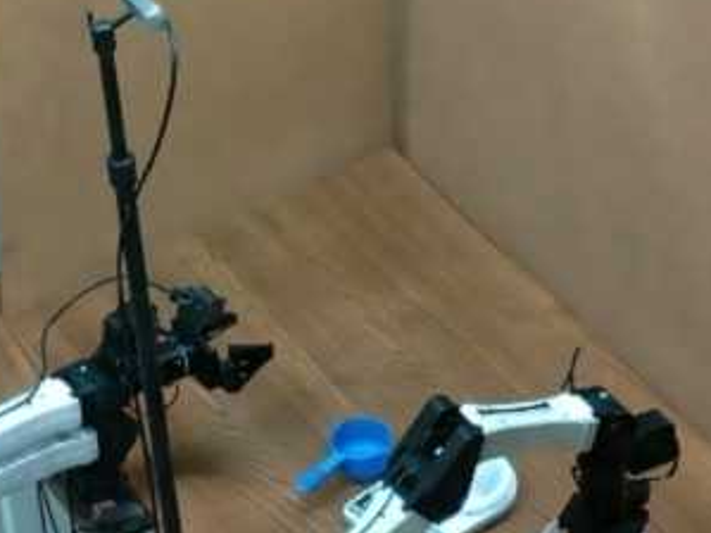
| range to the blue scoop seen at (348, 439) | 3.88 meters |
| range to the spot at (619, 101) | 3.80 meters |
| range to the spot at (524, 517) | 3.76 meters |
| range to the spot at (557, 493) | 3.80 meters |
| range to the spot at (514, 160) | 4.14 meters |
